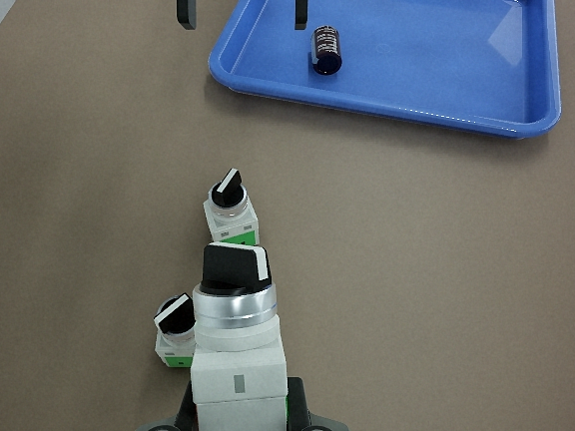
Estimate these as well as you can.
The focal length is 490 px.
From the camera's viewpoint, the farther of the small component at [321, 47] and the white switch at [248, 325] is the small component.
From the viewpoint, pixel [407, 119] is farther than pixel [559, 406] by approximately 14cm.
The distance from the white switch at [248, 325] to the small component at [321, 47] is 40cm.
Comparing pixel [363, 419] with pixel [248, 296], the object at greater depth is pixel [363, 419].
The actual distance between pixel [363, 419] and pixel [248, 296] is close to 21cm.
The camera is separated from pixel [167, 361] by 33cm.
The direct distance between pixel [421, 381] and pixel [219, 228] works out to 18cm.
